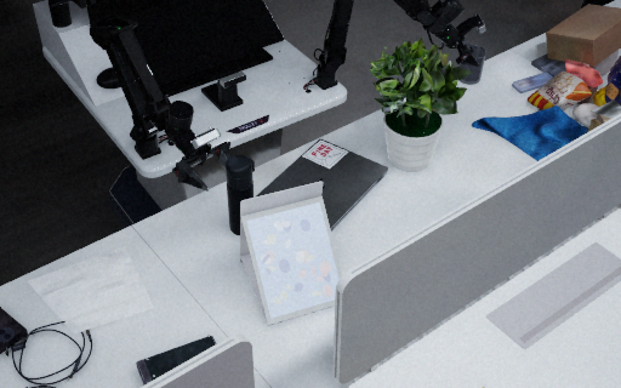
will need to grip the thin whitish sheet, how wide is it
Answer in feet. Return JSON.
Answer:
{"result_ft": 0.7}
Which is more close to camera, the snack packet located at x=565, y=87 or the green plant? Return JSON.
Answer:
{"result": "green plant"}
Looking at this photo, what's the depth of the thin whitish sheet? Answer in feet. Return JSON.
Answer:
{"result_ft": 6.2}
